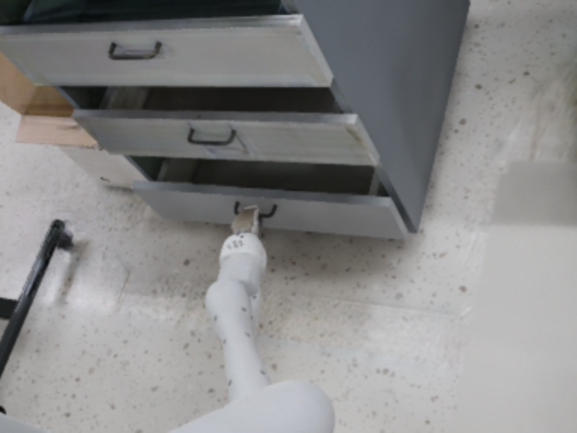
which is nearer, the spot at pixel (236, 155) or the spot at pixel (358, 119)
The nearer to the camera, of the spot at pixel (236, 155) and the spot at pixel (358, 119), is the spot at pixel (358, 119).
which is nearer, the spot at pixel (181, 17) or the spot at pixel (98, 169)
The nearer to the camera, of the spot at pixel (181, 17) and the spot at pixel (98, 169), is the spot at pixel (181, 17).
which is nearer, the spot at pixel (398, 39) or the spot at pixel (123, 39)
The nearer to the camera, of the spot at pixel (398, 39) and the spot at pixel (123, 39), is the spot at pixel (123, 39).
